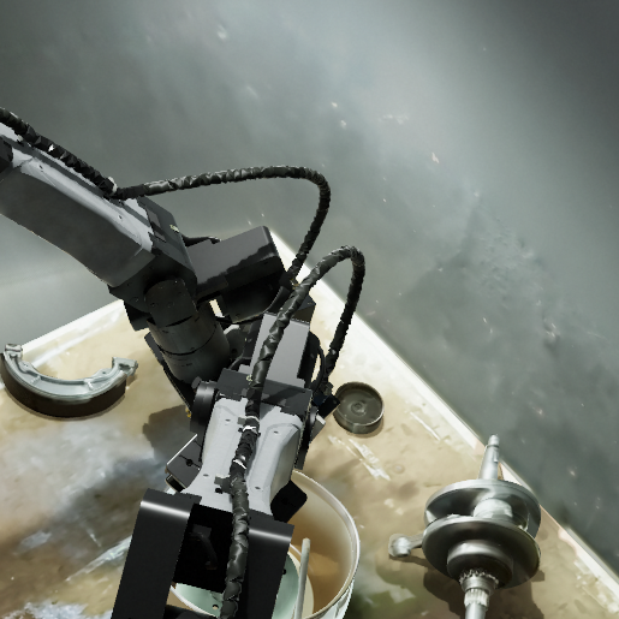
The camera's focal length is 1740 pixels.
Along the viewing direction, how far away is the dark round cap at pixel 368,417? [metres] 1.68 meters
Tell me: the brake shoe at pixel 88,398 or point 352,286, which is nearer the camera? Point 352,286
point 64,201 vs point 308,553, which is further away Point 308,553
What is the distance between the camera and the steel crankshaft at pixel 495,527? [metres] 1.50 meters
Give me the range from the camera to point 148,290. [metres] 1.39 meters
